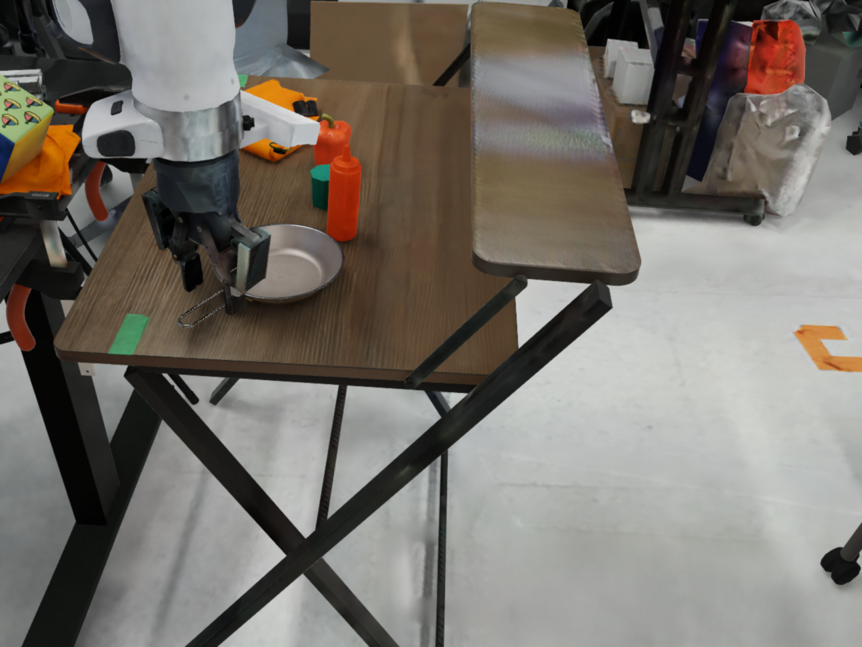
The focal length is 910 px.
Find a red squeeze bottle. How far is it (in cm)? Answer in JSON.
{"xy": [345, 207], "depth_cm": 99.9}
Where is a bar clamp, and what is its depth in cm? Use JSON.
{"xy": [37, 271], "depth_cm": 103.6}
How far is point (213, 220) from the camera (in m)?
0.817
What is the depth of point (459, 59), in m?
1.327
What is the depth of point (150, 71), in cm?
71.0
